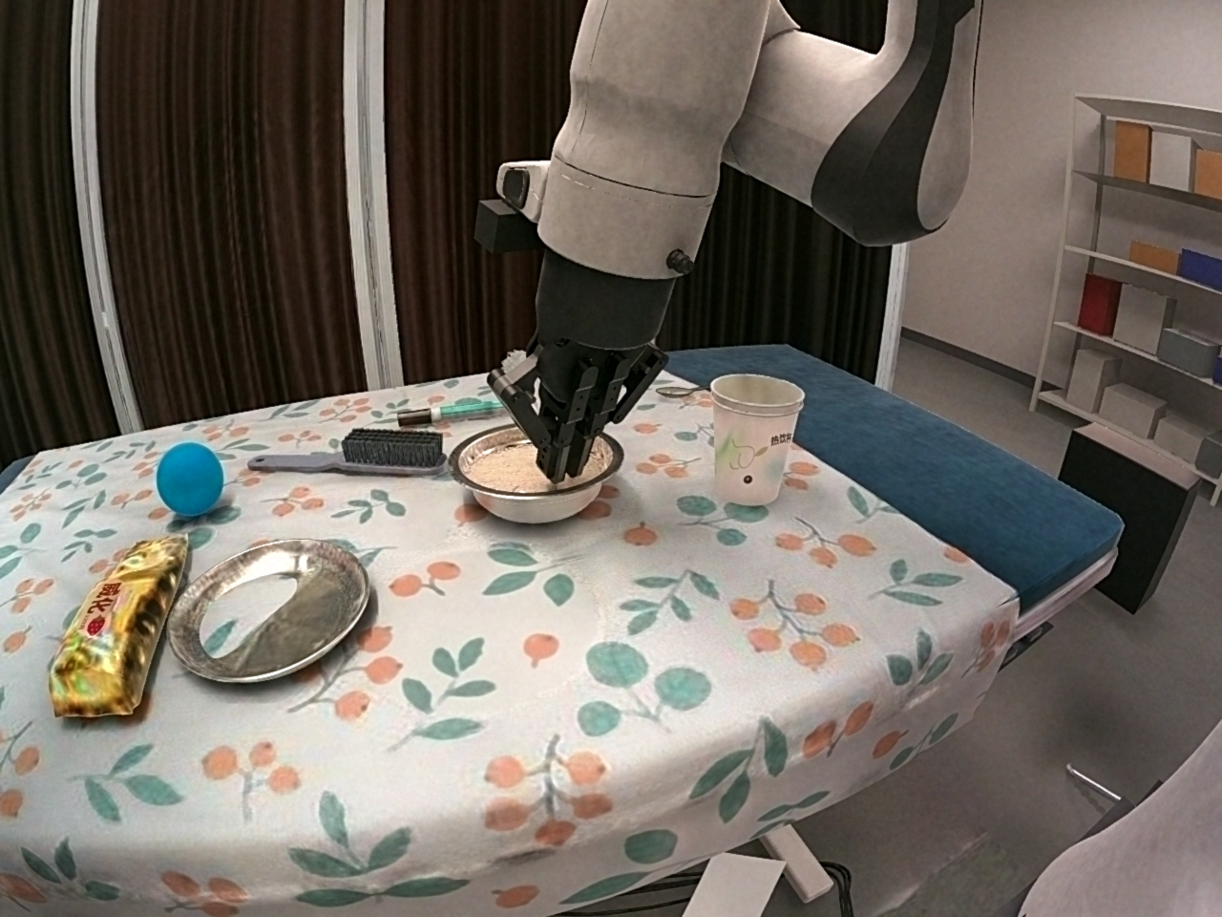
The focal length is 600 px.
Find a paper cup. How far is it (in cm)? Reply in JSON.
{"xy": [787, 399], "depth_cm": 45.8}
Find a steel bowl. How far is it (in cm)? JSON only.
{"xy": [495, 502], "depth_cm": 41.5}
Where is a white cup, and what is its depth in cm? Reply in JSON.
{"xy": [737, 443], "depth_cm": 43.1}
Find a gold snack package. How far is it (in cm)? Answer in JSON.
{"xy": [146, 574], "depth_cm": 30.4}
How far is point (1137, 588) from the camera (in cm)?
122.5
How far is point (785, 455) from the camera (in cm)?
44.1
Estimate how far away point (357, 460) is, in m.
0.495
